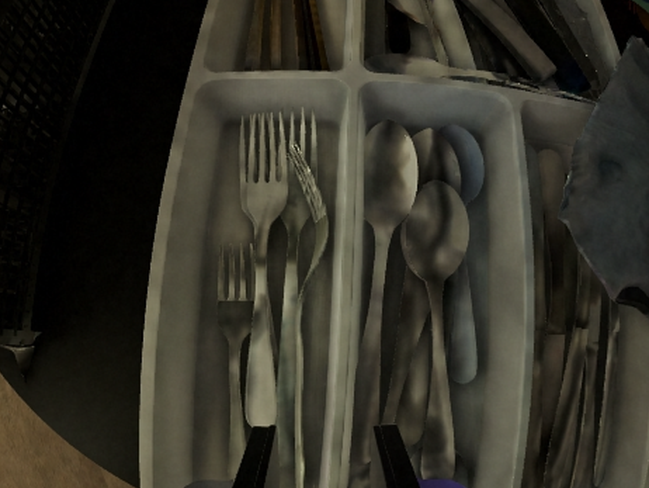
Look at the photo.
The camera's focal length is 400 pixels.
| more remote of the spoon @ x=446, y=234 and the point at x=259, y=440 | The spoon @ x=446, y=234. |
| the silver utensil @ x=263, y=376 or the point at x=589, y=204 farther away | The silver utensil @ x=263, y=376. |
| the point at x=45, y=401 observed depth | 21.9 cm. |
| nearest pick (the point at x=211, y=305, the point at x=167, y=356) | The point at x=167, y=356. |
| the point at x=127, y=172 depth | 24.9 cm. |
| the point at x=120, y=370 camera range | 22.2 cm. |
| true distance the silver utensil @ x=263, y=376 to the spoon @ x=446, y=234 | 12.5 cm. |
